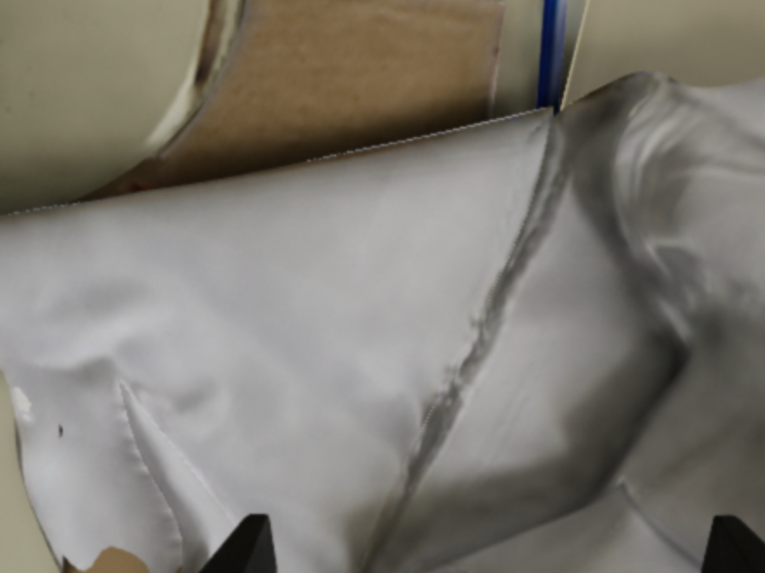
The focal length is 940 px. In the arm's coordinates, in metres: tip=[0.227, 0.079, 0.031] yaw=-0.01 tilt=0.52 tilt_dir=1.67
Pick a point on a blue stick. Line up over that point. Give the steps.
Blue stick: at (550, 79)
Going straight down, the gripper lands at: (495, 401)
Offset right in the image ~ 0.014 m
Offset up in the image ~ 0.086 m
Image right, in the arm's axes = (cos(yaw), sin(yaw)) = (cos(-0.01), sin(-0.01)) = (1.000, -0.010)
Image up, in the arm's axes = (-sin(yaw), cos(yaw)) = (0.010, 1.000)
Move = offset right * image right + offset up * image up = 0.014 * (1.000, -0.010) + 0.086 * (0.010, 1.000) = (0.015, 0.086) m
Goal = tip + move = (0.227, 0.079) + (0.015, 0.086) = (0.242, 0.165) m
Distance to move = sqrt(0.015**2 + 0.086**2) = 0.087 m
Lined up already (within 0.02 m)? 0.087 >= 0.02, so no
